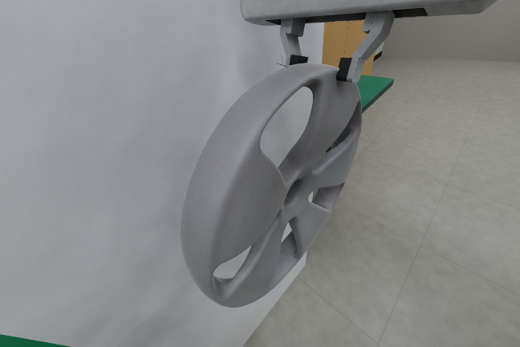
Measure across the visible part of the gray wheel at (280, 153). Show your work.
Real size ~ 21.5 cm
Opposite edges: (208, 297), (325, 64)
Size in the image = sqrt((325 - 208)**2 + (297 - 64)**2) = 261 px
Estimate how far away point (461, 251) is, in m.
1.097
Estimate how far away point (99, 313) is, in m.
0.288
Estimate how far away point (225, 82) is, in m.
0.280
